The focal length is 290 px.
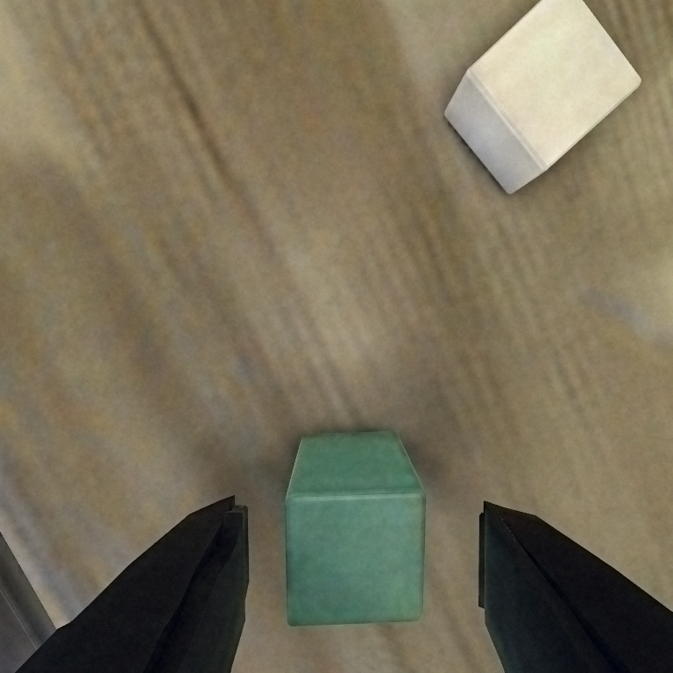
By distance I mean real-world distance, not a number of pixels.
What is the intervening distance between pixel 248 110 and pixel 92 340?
3.18 inches

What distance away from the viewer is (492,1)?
3.12 inches

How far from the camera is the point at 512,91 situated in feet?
0.218

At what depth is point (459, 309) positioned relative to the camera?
8.6 cm

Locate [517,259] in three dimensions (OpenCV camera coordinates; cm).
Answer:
(5.4, -2.3, 8.5)

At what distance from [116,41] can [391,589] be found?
154mm

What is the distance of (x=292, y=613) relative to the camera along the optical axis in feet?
0.201

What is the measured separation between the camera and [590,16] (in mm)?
65

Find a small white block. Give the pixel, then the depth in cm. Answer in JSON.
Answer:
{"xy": [495, 110], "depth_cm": 6.8}

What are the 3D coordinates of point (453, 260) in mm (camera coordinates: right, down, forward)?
(35, -22, 85)

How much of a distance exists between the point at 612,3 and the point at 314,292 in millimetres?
115

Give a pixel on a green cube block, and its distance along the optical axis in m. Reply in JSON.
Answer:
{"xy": [355, 565], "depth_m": 0.060}

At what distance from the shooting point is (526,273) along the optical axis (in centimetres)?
8.6

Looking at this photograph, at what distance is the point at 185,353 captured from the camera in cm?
8.7

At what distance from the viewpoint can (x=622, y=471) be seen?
0.091 metres

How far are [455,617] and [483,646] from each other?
0.047 feet
